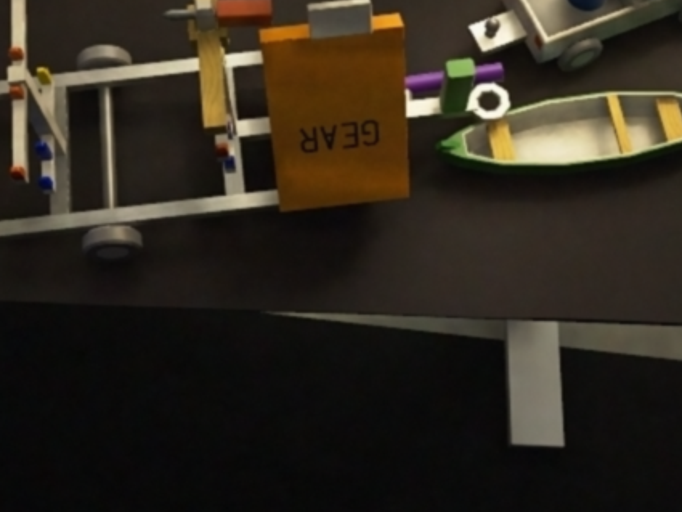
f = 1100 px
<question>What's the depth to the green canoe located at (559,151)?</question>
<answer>about 86 centimeters</answer>
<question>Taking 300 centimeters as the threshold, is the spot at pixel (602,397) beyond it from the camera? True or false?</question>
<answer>false</answer>
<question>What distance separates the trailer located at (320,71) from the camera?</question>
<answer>about 71 centimeters</answer>
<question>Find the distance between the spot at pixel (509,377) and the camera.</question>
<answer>about 154 centimeters</answer>
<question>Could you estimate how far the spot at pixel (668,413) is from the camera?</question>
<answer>about 155 centimeters</answer>
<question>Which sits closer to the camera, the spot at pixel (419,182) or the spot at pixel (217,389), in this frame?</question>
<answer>the spot at pixel (419,182)</answer>
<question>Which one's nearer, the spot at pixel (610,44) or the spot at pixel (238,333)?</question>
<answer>the spot at pixel (610,44)</answer>
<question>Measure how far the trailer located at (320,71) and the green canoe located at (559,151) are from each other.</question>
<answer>about 24 centimeters</answer>
